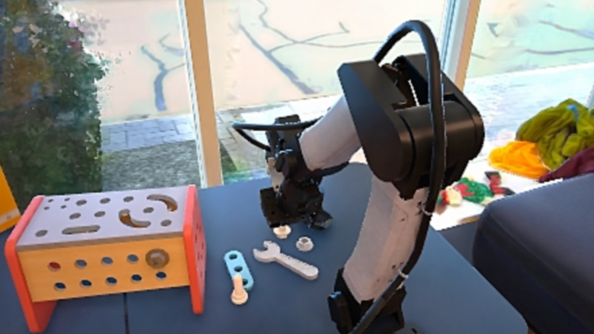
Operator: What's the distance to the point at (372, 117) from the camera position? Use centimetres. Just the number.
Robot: 39.3
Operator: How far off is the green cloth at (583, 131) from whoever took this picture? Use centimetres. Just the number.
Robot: 169.5
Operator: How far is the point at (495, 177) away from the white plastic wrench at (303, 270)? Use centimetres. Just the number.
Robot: 124.4
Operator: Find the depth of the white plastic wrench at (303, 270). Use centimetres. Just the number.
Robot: 78.0
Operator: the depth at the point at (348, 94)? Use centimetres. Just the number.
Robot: 42.4
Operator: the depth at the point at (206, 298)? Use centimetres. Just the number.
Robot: 73.2
